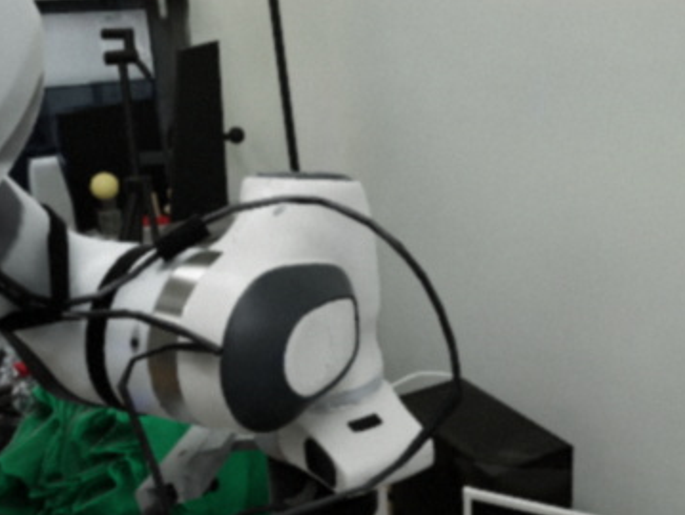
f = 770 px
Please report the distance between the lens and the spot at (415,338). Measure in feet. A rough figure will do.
Approx. 7 feet.

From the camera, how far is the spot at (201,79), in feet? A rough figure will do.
Approx. 8 feet.

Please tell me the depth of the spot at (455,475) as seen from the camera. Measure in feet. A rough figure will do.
Approx. 5 feet.

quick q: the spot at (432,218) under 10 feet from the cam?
Yes.

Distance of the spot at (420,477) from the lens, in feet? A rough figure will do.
Approx. 6 feet.

